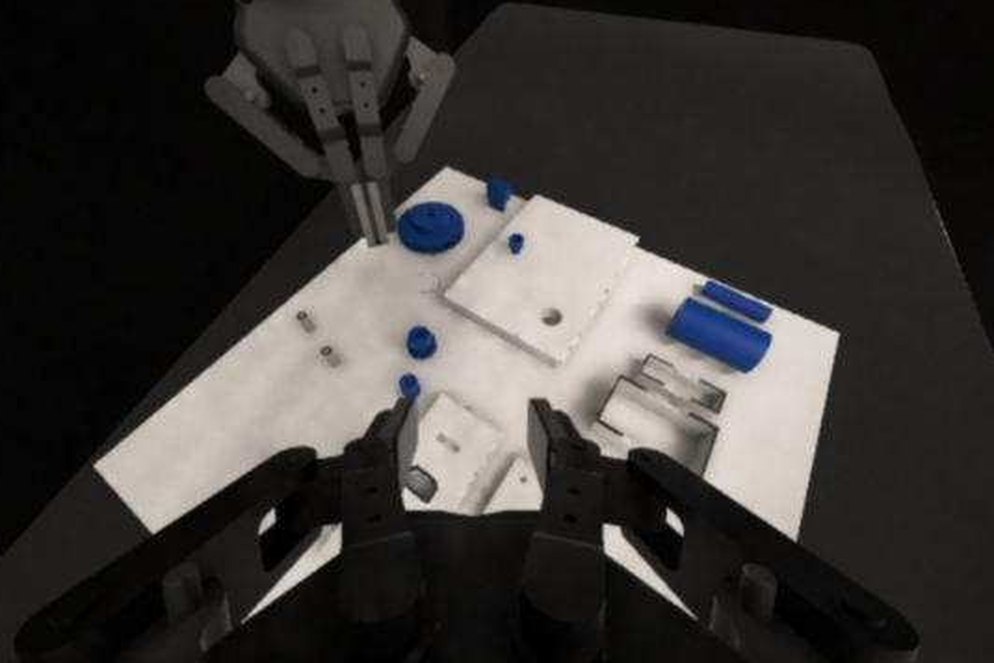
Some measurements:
[INFO] width of the large blue cylinder at [736, 338] in scene (cm): 3
[INFO] object width the large blue gear at [430, 227] (cm): 6
[INFO] the large blue gear at [430, 227] distance from viewpoint (cm): 34
